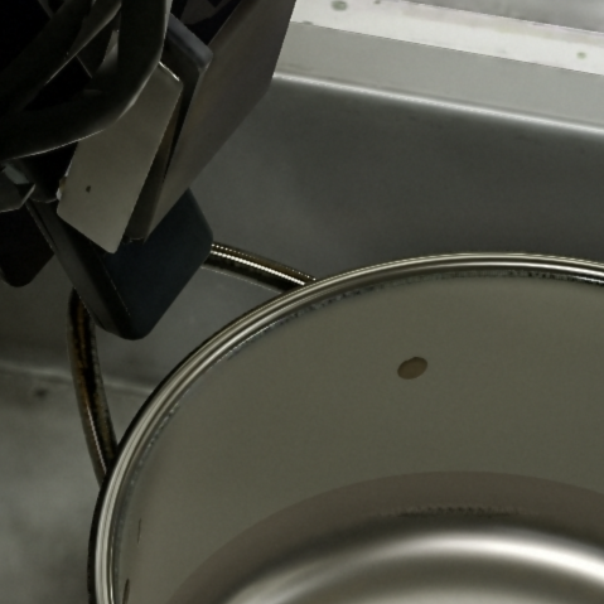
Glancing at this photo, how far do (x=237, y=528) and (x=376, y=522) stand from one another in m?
0.03

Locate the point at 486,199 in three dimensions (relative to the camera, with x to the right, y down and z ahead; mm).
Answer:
(30, -16, 496)

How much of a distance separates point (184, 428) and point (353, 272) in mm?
37

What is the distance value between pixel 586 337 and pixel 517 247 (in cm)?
2.6

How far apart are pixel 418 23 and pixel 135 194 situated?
0.419 feet

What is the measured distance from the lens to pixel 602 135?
486mm

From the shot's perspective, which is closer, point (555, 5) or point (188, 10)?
point (188, 10)

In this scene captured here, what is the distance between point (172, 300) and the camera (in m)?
0.45

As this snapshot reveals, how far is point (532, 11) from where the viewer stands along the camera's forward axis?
50.3 cm

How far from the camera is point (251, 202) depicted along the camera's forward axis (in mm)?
502

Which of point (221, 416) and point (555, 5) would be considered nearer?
point (221, 416)

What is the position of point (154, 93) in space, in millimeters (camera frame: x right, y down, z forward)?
(-17, -24, 357)

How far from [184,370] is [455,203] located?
0.07m

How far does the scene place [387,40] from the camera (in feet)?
1.62

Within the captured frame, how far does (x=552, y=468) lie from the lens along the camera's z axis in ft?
1.65

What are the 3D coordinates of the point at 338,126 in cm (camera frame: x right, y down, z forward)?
(0.6, -2.8, 49.0)

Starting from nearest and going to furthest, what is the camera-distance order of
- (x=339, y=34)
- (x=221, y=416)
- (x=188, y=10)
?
(x=188, y=10)
(x=221, y=416)
(x=339, y=34)

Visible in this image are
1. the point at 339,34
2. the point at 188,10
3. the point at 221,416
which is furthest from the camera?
the point at 339,34

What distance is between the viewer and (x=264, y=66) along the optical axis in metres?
0.39

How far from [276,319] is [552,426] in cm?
5.9

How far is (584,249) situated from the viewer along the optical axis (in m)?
0.50

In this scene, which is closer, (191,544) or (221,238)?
(191,544)

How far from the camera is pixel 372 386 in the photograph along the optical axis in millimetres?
483
